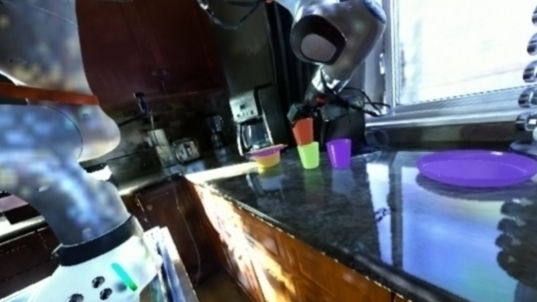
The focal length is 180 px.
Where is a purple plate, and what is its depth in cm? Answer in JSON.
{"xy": [512, 172], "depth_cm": 37.4}
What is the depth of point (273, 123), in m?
0.927
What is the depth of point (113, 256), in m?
0.359
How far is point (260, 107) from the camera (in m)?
0.875
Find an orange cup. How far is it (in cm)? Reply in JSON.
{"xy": [301, 130], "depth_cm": 61.5}
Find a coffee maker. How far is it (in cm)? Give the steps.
Location: (252, 132)
Endpoints: (238, 139), (267, 131)
Apparent size = sqrt((267 - 238)^2 + (139 - 131)^2) = 30 px
True size: about 15.4 cm
Depth = focal length * true size / apparent size = 180 * 15.4 / 30 = 92.4 cm
